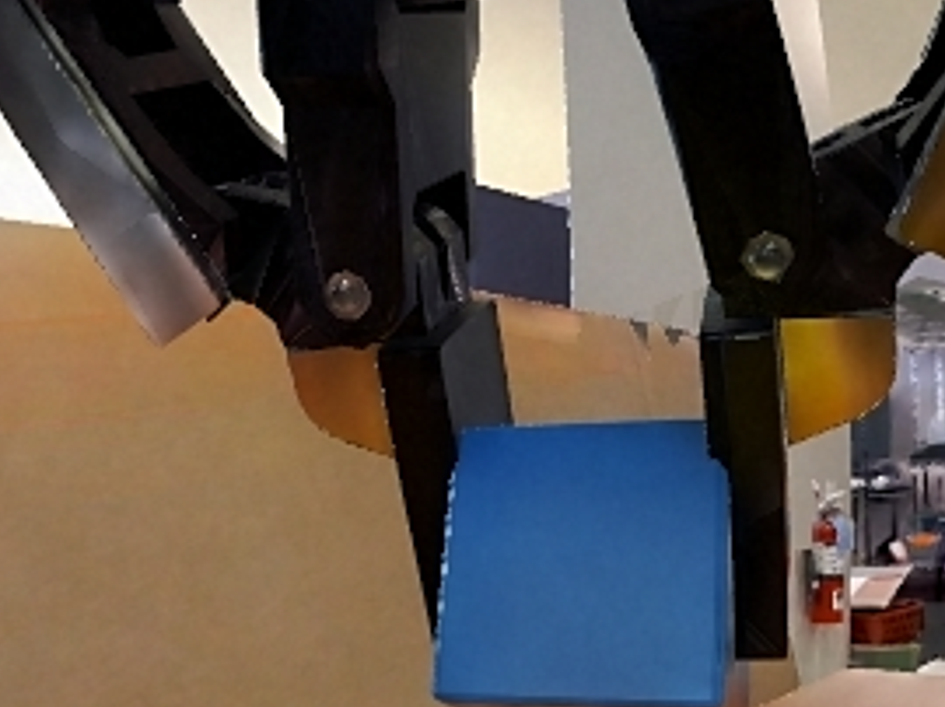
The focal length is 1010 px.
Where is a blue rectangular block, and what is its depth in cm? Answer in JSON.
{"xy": [610, 635], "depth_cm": 9.2}
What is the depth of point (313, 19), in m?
0.08
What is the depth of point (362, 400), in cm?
10.9
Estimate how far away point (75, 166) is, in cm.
9.8
